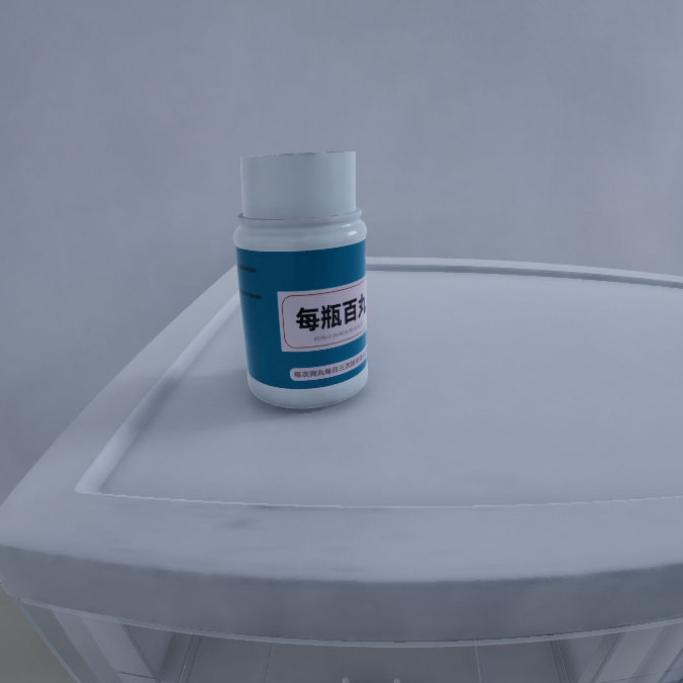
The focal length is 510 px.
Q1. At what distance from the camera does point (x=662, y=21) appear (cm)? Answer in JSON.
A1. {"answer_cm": 40.1}

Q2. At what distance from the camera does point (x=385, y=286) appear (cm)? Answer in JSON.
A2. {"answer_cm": 25.5}

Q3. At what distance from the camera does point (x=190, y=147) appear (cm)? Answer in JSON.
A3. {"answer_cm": 30.3}

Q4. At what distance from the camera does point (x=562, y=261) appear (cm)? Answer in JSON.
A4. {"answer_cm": 45.7}

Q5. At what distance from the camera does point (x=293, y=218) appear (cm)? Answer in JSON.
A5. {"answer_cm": 12.2}

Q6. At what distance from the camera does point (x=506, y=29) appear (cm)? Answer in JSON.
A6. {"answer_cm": 35.0}

